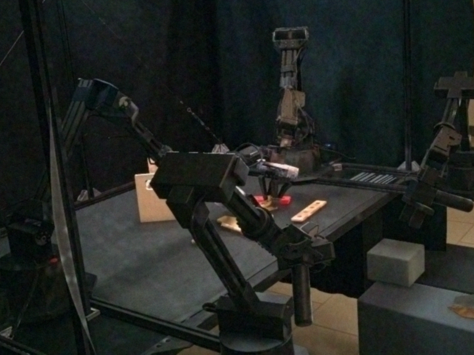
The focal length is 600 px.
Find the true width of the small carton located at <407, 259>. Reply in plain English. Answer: Best guess: 18 centimetres.
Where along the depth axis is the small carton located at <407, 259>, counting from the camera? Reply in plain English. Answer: 165 centimetres.
